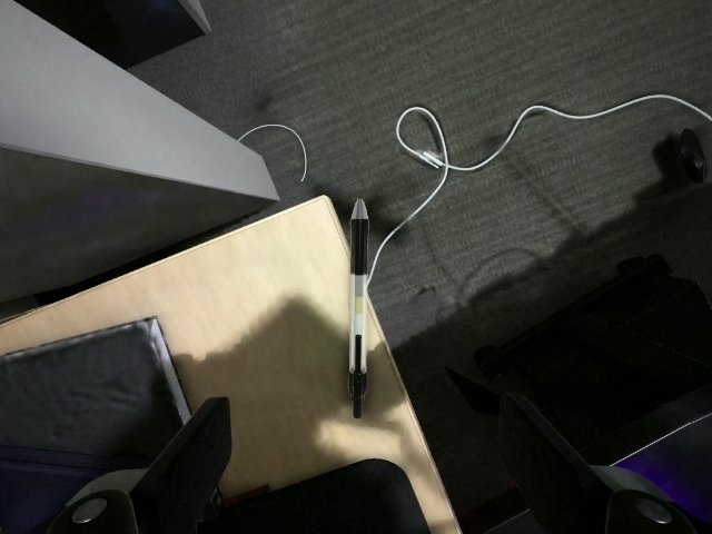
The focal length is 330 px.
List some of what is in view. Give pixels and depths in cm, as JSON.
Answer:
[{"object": "pen", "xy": [359, 303], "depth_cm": 20.1}]

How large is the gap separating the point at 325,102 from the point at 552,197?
2.278ft

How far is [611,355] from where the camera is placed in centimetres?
67.2

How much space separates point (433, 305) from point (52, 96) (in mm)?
904

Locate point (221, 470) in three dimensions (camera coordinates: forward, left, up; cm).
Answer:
(9.7, 4.0, -6.0)

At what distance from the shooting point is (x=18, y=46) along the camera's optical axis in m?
0.244

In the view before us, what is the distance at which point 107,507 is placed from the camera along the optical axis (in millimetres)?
59

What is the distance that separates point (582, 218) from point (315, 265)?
101.2 centimetres

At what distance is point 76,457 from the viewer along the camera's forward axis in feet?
0.693

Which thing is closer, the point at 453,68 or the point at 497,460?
the point at 453,68

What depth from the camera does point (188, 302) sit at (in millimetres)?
213

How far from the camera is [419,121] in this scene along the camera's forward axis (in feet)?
2.975

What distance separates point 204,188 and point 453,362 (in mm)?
851

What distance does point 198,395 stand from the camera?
22.3 centimetres

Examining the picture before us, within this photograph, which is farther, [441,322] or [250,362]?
[441,322]

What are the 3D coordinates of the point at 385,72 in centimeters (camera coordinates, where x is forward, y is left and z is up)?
(88.8, -8.0, 52.6)

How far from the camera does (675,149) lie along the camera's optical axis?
91.5cm

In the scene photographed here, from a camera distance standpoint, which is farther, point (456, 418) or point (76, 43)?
point (456, 418)
